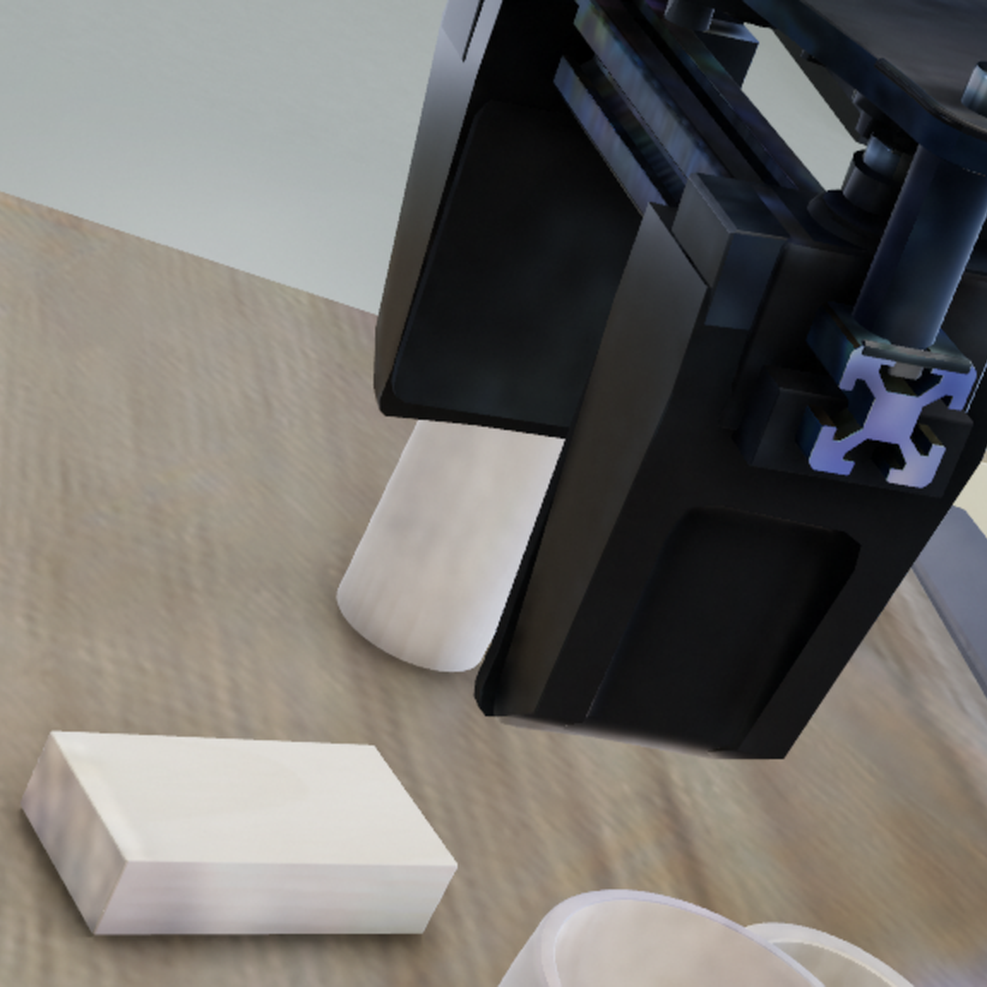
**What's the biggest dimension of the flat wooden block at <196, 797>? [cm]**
Approx. 6.3 centimetres

